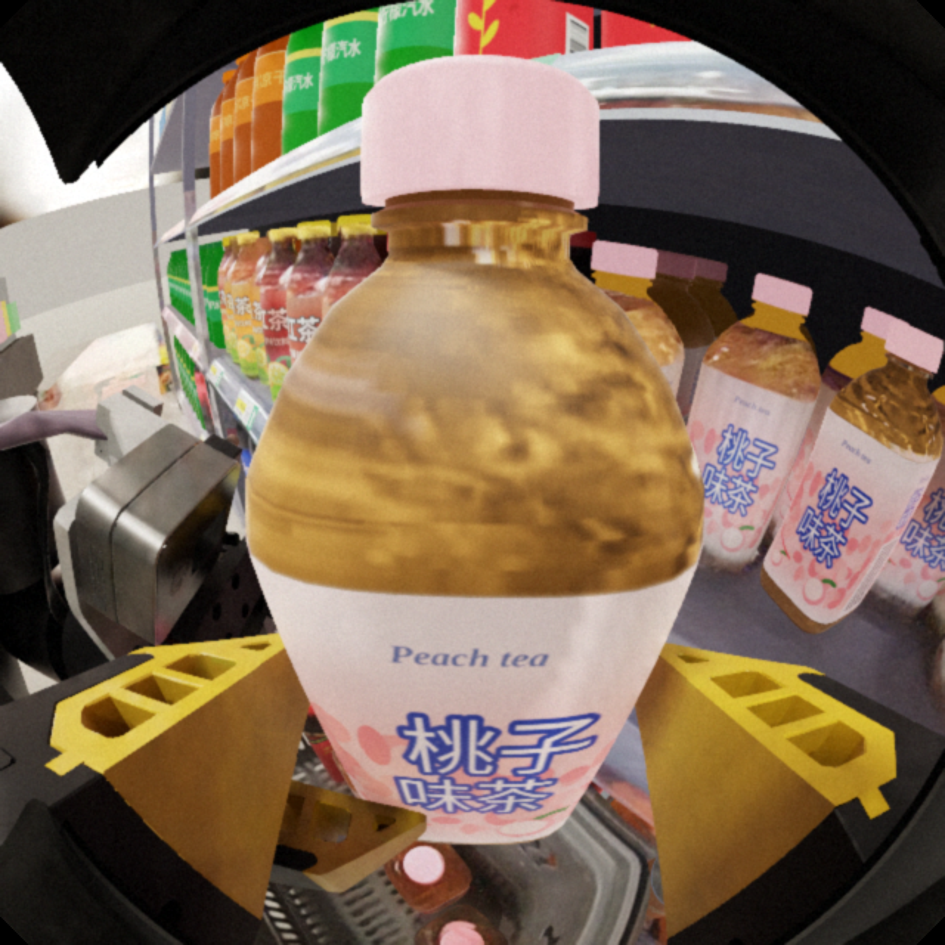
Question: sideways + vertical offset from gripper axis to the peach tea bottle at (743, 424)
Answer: Right 17 centimetres, up 1 centimetre

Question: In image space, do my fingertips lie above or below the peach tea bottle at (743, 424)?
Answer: Below

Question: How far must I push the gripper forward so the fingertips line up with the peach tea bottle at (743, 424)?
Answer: 18 centimetres

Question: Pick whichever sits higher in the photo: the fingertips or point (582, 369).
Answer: Point (582, 369)

